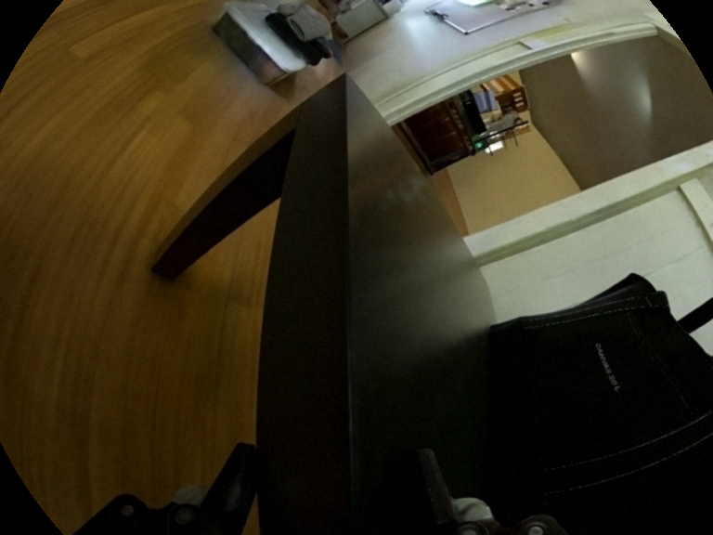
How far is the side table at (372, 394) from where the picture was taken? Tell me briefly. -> About 0.085 metres from the camera.
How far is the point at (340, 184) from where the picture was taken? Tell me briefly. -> About 0.123 metres from the camera.
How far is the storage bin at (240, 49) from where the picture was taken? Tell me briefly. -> About 0.729 metres from the camera.
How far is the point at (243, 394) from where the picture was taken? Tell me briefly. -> About 0.473 metres from the camera.
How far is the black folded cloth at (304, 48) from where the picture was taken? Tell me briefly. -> About 0.880 metres from the camera.
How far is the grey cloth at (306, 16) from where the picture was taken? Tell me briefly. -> About 0.866 metres from the camera.
